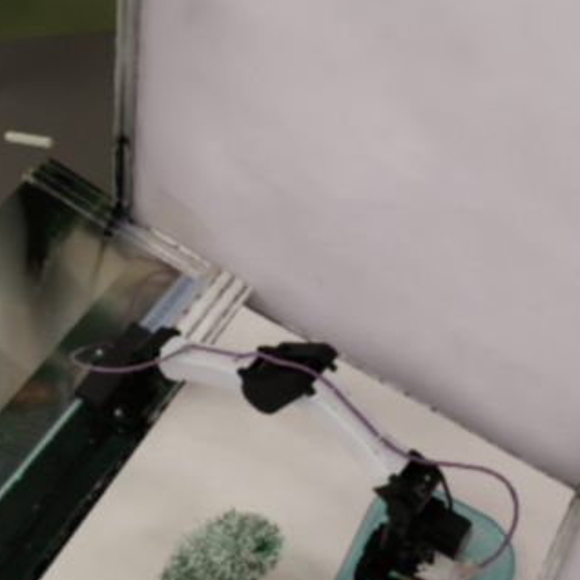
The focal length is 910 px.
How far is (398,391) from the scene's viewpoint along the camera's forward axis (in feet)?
5.759

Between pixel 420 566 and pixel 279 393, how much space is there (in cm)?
37.0

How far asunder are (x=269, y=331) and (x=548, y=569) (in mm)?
665

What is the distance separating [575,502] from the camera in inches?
65.89

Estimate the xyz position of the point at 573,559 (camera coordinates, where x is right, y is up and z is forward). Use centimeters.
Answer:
(48.3, -46.2, 153.9)

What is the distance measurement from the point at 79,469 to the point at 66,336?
27.3 cm

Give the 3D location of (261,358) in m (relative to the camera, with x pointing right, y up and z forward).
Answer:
(-0.044, -0.106, 1.361)

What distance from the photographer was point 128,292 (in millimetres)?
1736

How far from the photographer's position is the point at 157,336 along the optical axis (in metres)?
1.493

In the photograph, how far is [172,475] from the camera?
5.007 feet

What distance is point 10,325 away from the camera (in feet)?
5.393

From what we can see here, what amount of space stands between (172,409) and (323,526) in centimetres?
33.9

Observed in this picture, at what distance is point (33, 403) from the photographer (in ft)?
5.112

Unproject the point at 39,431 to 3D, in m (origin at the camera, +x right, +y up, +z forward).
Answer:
(-0.435, -0.245, 1.529)

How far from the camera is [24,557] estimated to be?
138.9 cm

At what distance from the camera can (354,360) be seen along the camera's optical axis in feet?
5.804
